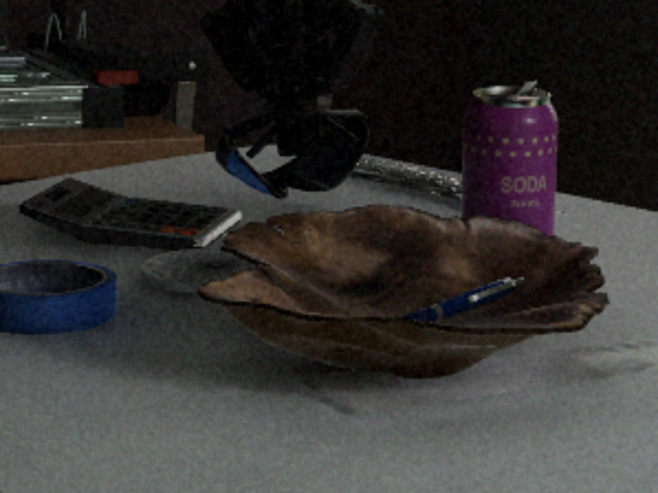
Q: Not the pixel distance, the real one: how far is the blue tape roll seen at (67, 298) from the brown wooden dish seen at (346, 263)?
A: ~0.18 meters.
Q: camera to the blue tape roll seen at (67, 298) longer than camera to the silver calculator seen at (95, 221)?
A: No.
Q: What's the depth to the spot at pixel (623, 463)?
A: ~1.08 meters.
